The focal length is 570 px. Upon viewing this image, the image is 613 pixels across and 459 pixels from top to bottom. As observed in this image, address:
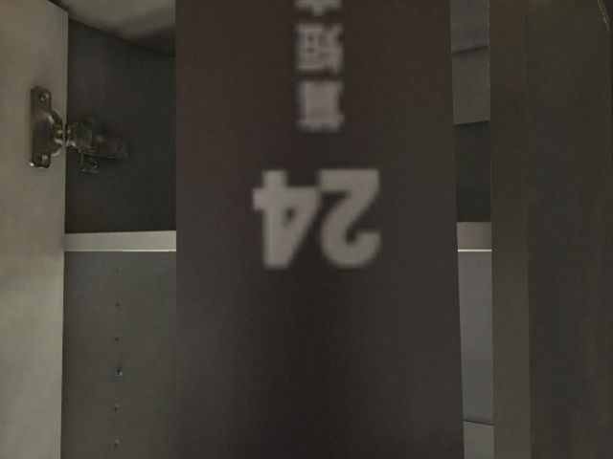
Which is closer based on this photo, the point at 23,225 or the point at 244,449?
the point at 244,449

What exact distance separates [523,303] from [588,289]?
16.7 cm

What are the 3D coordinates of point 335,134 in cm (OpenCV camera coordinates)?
(0.4, -1.2, 7.1)

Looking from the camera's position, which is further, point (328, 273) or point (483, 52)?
point (483, 52)

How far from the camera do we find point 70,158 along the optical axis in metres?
0.484

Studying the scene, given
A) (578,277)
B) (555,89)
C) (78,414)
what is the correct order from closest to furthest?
(555,89)
(578,277)
(78,414)

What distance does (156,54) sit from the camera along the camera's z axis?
56.5cm

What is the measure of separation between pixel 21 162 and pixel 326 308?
405 millimetres

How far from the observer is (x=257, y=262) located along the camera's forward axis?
70mm

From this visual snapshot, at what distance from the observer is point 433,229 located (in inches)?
2.81

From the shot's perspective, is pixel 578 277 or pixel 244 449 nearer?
pixel 244 449

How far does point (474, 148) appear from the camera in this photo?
0.558 metres

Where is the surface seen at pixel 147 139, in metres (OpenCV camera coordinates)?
(-0.154, -0.087, 0.553)

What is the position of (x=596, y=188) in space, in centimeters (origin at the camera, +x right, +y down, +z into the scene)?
(21.2, -3.0, 42.0)

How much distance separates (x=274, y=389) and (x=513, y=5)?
0.232 meters

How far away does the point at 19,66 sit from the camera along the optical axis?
16.22 inches

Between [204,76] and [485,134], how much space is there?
0.520 metres

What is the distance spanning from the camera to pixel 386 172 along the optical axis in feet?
0.233

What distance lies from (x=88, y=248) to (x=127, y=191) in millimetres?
107

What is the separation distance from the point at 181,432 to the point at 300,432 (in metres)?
0.015

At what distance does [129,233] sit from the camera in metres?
0.412

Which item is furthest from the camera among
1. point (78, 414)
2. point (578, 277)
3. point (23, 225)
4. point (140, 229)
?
point (140, 229)

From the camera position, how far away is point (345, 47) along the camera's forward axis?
2.82 inches
